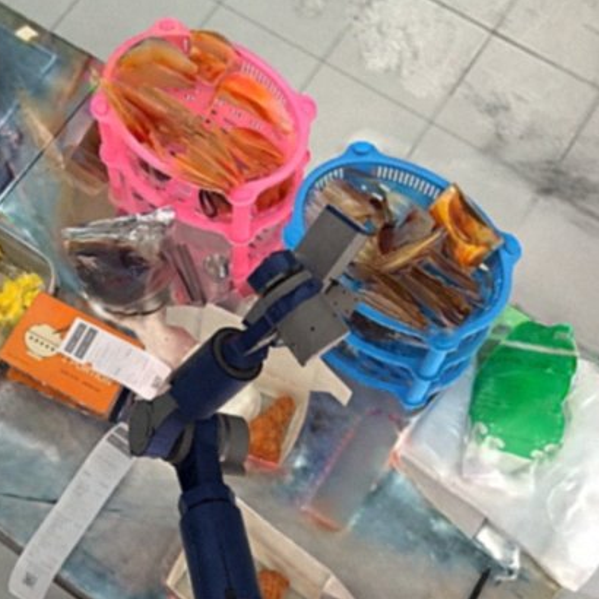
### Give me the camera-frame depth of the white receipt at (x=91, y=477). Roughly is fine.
Roughly 1.8 m.

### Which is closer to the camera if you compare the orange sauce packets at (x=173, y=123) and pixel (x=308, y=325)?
Pixel (x=308, y=325).

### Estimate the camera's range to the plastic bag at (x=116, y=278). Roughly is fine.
Roughly 1.8 m.

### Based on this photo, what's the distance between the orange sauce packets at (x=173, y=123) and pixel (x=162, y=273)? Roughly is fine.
Roughly 0.3 m.

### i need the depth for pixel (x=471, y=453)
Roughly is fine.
Roughly 1.8 m.

